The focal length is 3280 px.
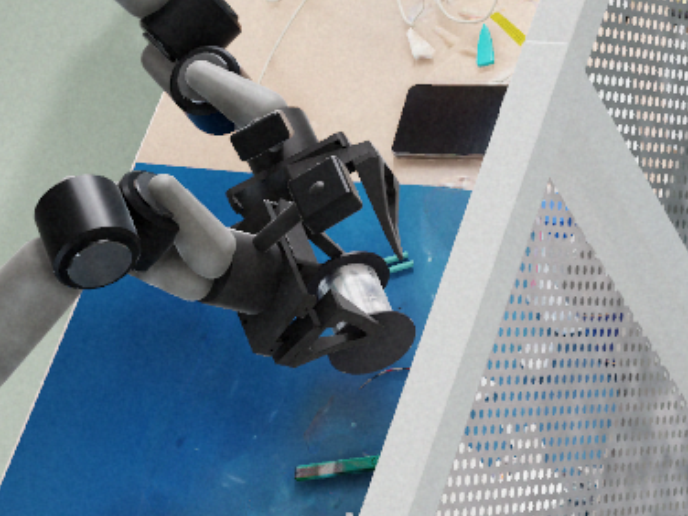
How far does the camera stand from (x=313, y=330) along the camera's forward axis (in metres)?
2.359

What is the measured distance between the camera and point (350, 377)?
8.465 ft

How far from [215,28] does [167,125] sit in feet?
0.832

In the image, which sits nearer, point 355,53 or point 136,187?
point 136,187

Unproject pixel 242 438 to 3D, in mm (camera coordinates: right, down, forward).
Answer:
(-80, 142, 2588)

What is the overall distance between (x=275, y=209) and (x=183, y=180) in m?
0.352

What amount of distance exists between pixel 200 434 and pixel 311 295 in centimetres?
30.1

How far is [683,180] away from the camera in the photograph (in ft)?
7.049

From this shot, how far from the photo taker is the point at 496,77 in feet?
8.811

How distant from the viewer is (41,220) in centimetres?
228.2

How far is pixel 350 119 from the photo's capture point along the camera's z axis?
2720 millimetres

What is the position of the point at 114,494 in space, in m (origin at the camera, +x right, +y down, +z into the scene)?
(-0.183, 0.188, 2.606)

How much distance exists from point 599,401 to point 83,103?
6.256 ft

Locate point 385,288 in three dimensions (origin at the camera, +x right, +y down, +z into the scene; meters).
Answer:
(0.033, 0.024, 2.613)

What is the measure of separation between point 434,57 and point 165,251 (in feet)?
1.522

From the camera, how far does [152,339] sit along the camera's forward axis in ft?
8.774

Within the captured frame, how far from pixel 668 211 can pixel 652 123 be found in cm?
7.2

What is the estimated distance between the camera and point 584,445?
2035 mm

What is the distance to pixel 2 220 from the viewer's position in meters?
3.828
